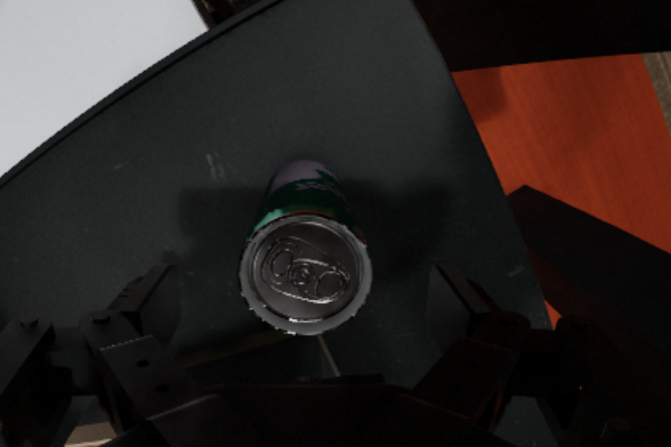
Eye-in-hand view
Q: How wide must the gripper open to fit around the green can?
A: 5.1 cm or so.
Q: What's the range from the camera to the green can?
A: Roughly 16.5 cm.
